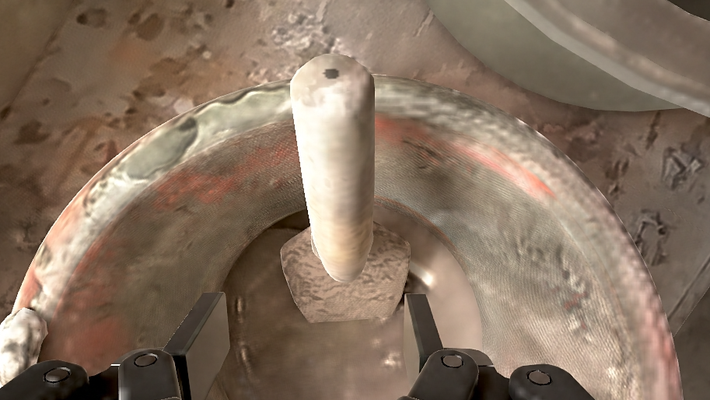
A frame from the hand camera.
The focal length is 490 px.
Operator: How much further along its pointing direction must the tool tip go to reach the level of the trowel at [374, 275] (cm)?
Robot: 15.6 cm from the fingertips.
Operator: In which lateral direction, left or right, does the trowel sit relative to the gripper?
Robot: Looks like right.
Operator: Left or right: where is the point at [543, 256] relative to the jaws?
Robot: Pretty sure it's right.
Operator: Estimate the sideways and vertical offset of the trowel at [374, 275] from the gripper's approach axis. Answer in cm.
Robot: It's 2.5 cm to the right and 5.4 cm down in the gripper's frame.
